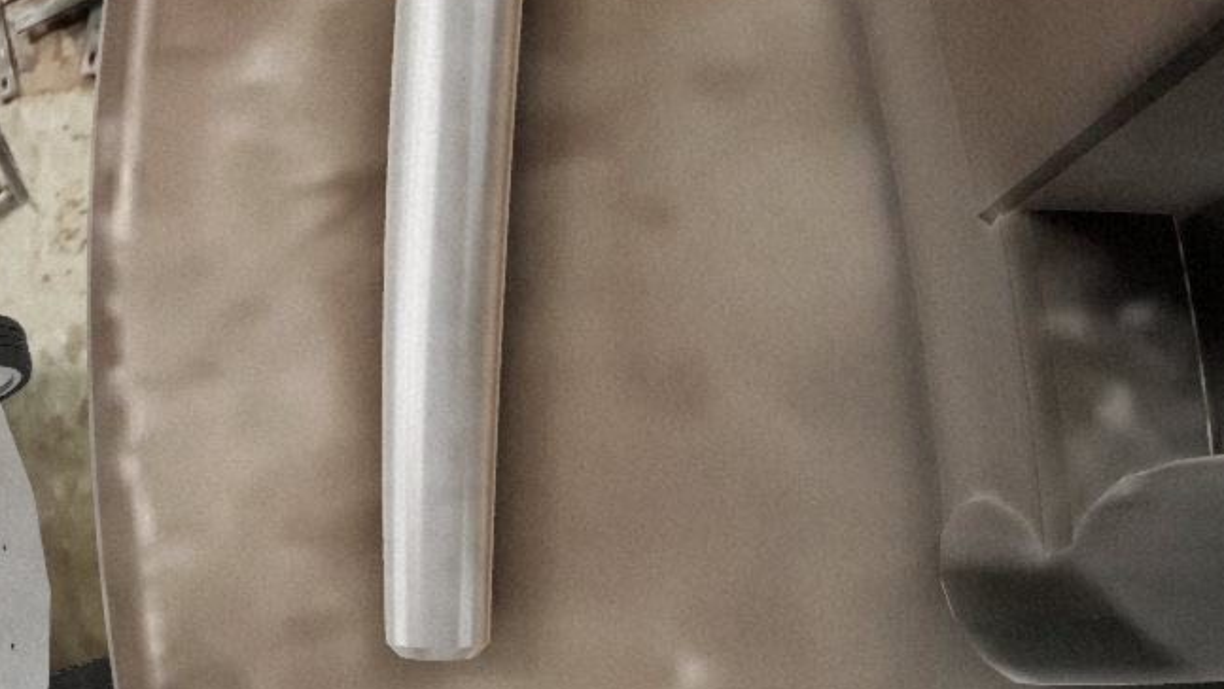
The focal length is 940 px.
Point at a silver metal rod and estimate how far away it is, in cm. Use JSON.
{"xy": [441, 218], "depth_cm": 9.3}
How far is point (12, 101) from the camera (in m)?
0.808
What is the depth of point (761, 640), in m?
0.108
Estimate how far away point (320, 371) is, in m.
0.106
